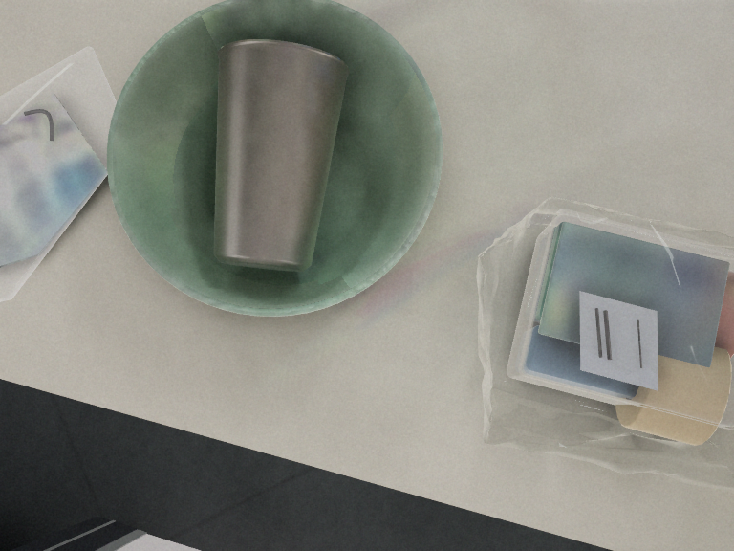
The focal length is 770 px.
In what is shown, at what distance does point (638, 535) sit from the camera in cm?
34.4

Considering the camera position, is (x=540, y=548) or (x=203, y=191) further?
(x=540, y=548)

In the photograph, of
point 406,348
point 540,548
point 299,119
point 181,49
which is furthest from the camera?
point 540,548

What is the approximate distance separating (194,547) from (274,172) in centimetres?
90.8

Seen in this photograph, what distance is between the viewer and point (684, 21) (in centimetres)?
38.4

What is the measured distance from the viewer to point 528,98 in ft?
1.242

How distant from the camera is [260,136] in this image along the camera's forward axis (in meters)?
0.311

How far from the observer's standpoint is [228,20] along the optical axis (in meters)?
0.337

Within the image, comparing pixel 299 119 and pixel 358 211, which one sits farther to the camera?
pixel 358 211

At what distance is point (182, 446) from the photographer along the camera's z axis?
111.0cm

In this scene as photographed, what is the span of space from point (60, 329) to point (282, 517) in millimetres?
794

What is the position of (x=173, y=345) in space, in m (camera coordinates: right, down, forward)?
(-0.091, 0.033, 0.362)

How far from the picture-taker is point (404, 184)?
13.70 inches

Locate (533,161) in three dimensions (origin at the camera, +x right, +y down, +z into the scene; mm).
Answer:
(81, -55, 373)

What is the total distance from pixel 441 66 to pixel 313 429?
0.187m

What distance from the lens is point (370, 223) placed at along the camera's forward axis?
35.6cm

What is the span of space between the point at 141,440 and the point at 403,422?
0.849 metres
